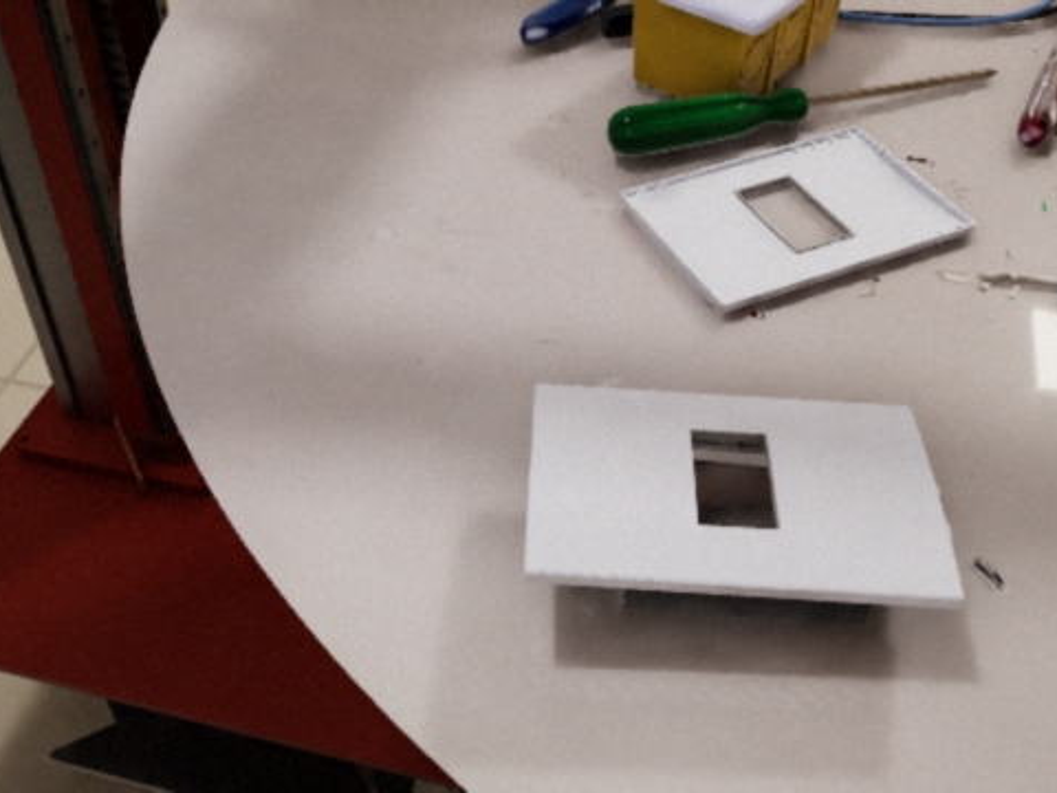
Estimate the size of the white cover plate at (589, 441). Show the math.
Real size ≈ 12.0 cm
Opposite edges: (528, 482), (942, 508)
Size in pixels = √((942 − 528)² + (508 − 482)²) = 415 px
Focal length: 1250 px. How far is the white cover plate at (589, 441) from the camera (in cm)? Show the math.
Distance = focal length × real size / size in pixels = 1250 × 12.0 / 415 = 36.1 cm
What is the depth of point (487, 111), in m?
0.571
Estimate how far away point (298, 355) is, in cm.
45.1
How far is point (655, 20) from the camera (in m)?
0.558
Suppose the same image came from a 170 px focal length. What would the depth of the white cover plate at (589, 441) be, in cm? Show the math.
Distance = focal length × real size / size in pixels = 170 × 12.0 / 415 = 4.9 cm
